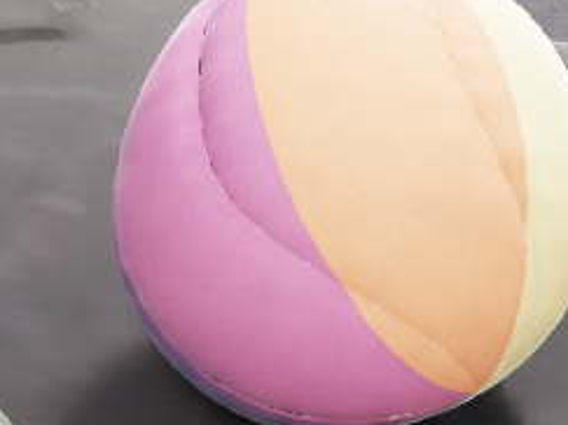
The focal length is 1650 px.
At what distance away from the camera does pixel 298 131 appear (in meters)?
0.33

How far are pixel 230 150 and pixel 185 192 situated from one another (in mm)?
14

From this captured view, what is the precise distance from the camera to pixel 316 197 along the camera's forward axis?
32.9 cm

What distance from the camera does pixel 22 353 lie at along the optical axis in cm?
40.8

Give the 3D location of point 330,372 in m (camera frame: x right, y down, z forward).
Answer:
(0.010, 0.033, 0.341)

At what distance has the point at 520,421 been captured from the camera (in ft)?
1.31

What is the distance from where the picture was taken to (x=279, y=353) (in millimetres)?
342

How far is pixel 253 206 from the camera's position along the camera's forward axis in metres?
0.34

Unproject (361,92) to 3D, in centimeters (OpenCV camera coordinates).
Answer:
(1.5, -2.4, 33.2)

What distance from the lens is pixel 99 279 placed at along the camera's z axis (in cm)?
44.7

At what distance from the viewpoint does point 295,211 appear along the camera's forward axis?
13.02 inches

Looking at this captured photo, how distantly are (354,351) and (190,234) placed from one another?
0.04m

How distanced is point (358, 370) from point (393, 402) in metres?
0.01

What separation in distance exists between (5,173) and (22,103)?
0.06 meters
